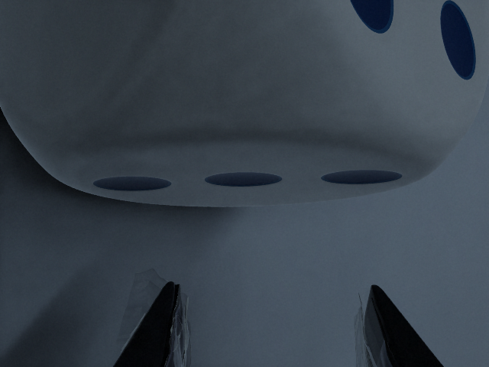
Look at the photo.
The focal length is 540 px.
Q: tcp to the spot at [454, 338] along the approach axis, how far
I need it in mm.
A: approx. 88 mm
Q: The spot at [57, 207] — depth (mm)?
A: approx. 128 mm
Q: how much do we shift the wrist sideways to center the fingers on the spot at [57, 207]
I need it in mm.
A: left by 50 mm
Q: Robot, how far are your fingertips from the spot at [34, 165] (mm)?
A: approx. 64 mm
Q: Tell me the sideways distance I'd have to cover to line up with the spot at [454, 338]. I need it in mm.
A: right by 97 mm
